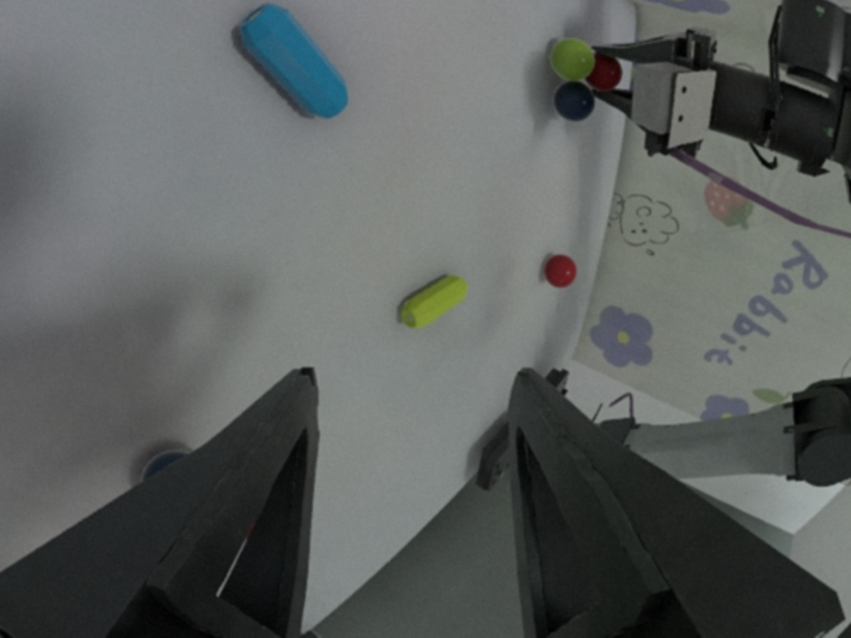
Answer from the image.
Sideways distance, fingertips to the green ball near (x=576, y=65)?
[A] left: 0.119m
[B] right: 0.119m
B
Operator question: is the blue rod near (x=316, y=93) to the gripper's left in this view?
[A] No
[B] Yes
B
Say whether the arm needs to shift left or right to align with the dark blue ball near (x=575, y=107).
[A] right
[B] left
A
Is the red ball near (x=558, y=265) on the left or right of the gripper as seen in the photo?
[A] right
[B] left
A
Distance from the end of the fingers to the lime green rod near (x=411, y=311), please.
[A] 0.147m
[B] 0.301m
A
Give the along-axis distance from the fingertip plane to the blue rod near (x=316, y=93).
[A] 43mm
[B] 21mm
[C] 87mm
C
